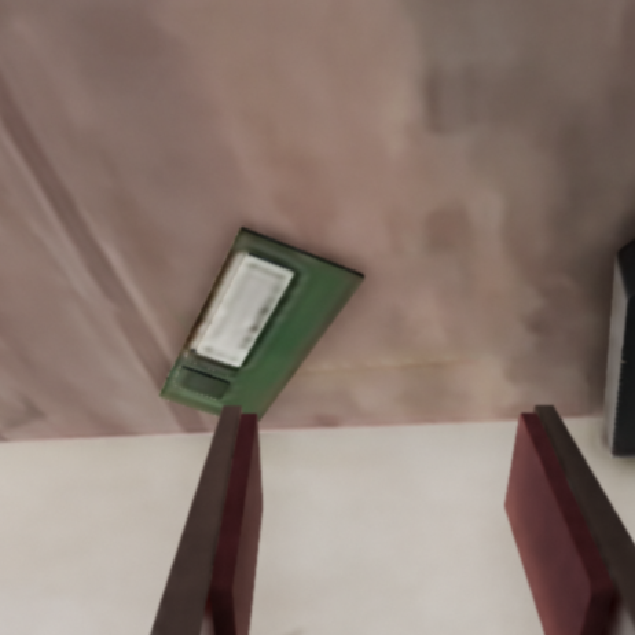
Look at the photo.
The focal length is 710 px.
can u tell if the green memory module is left or right of gripper
left
To center the surface at (x=333, y=613) on the gripper's axis, what sideways and vertical motion is required, in centimeters? Positive means left and up.
(1.0, -5.5)
Along the approach axis only, how far from the fingertips to the green memory module, in centimeters?
5.2
In the approach direction, what's the distance between the fingertips and the surface at (x=333, y=613), in centimeters?
1.0
